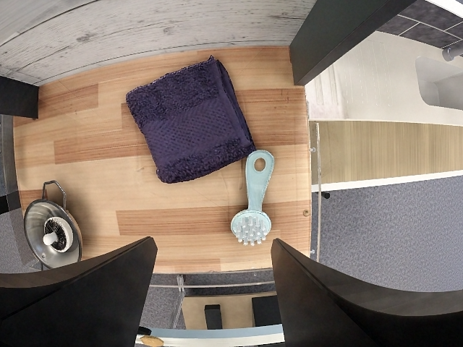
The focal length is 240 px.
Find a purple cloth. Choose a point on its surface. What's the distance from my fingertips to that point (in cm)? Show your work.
Where the fingertips would meet: pixel (212, 244), depth ≈ 11.4 cm
Purple cloth: pixel (192, 116), depth ≈ 22.9 cm
Forward = object depth - fingertip depth = 22.9 - 11.4 = 11.5 cm
Right of the fingertips ≈ -2.9 cm
Down from the fingertips ≈ -9.3 cm
Distance = √(forward² + right² + down²) = √(11.5² + (-2.9)² + (-9.3)²) = 15.1 cm
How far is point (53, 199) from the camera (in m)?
0.25
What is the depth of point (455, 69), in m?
0.24
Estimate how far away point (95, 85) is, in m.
0.23
